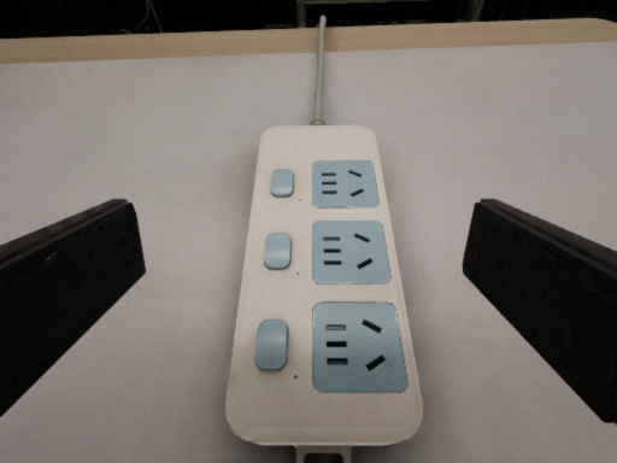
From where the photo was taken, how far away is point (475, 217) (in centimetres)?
9.0

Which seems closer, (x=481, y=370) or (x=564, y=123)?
(x=481, y=370)

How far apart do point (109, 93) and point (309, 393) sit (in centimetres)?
28.6

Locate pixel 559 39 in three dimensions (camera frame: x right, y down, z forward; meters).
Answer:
(0.269, -0.206, 0.349)

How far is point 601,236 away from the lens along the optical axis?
0.183 meters

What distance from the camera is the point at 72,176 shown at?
0.708 ft

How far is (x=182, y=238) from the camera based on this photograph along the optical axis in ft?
0.612

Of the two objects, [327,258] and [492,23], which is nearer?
[327,258]

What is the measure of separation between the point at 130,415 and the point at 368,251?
12.2 cm

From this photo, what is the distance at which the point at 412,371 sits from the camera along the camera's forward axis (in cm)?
11.8

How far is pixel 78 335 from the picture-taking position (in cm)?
7.0

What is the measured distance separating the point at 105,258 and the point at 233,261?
0.099m

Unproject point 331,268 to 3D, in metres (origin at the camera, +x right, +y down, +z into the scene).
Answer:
(0.010, 0.016, 0.142)

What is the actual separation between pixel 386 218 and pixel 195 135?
0.158 meters

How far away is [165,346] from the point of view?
0.152 m

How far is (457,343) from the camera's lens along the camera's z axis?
15.1cm

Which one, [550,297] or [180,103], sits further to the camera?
[180,103]
